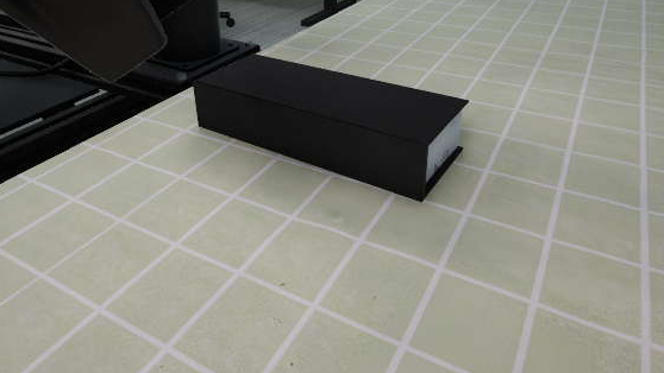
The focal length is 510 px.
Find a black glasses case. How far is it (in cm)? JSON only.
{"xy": [412, 157], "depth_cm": 26.8}
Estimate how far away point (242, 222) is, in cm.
26.7
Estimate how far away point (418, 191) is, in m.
0.274
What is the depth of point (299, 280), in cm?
22.8
